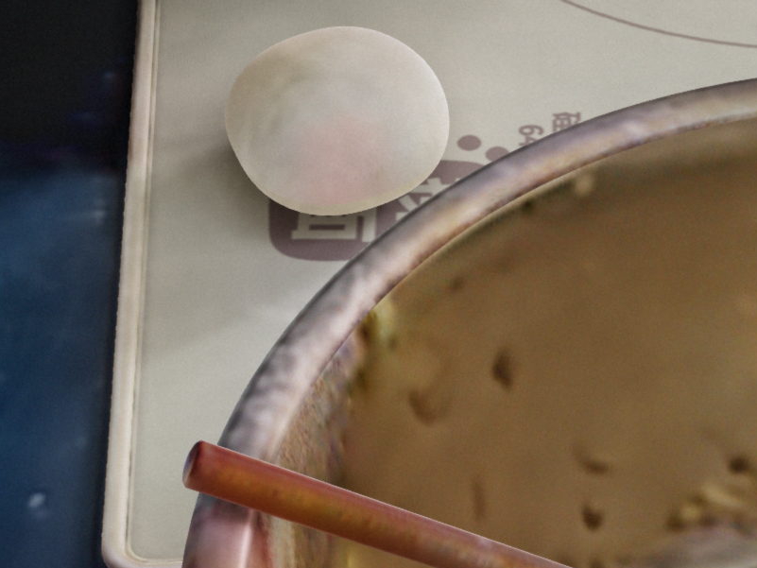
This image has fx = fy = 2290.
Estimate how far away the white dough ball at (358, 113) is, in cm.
62.3
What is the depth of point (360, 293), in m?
0.45
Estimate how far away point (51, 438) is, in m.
0.58
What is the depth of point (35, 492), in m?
0.56
